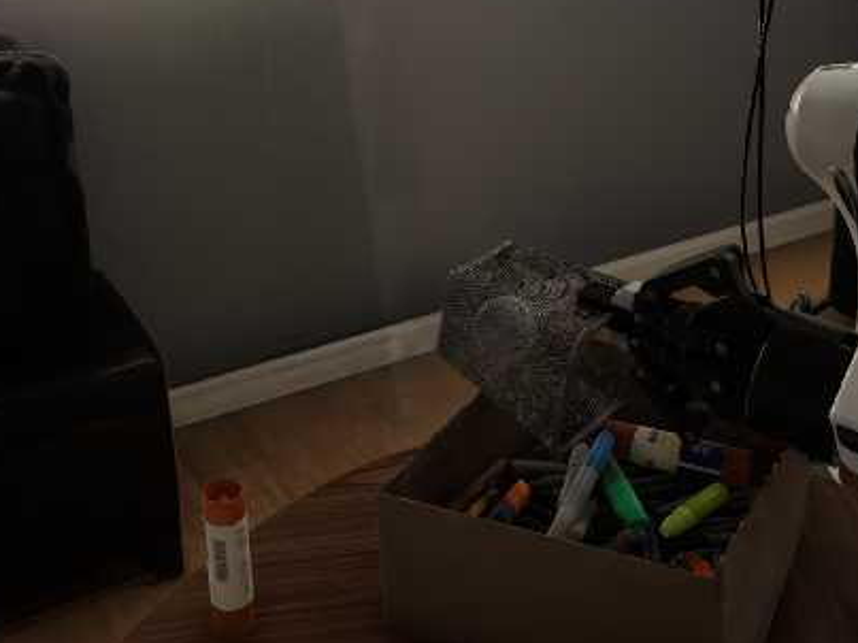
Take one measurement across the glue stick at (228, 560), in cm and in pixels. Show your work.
Real size ≈ 8.3 cm
Edges: (221, 479), (233, 610)
Size in pixels = √((233 − 221)² + (610 − 479)²) = 132 px
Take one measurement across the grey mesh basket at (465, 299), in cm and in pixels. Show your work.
Real size ≈ 14.6 cm
Edges: (468, 262), (627, 399)
Size in pixels = √((627 − 468)² + (399 − 262)²) = 210 px
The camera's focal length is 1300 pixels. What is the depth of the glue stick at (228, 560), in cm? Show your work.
Depth = focal length × real size ÷ size in pixels = 1300 × 8.3 ÷ 132 = 81.7 cm
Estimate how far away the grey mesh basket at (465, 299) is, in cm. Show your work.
Depth = focal length × real size ÷ size in pixels = 1300 × 14.6 ÷ 210 = 90.4 cm
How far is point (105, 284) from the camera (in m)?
2.40
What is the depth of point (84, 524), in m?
2.20
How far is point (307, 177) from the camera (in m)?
2.73
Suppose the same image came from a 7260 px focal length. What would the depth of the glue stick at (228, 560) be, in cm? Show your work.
Depth = focal length × real size ÷ size in pixels = 7260 × 8.3 ÷ 132 = 456.5 cm
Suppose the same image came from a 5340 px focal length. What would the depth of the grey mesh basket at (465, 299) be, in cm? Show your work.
Depth = focal length × real size ÷ size in pixels = 5340 × 14.6 ÷ 210 = 371.3 cm
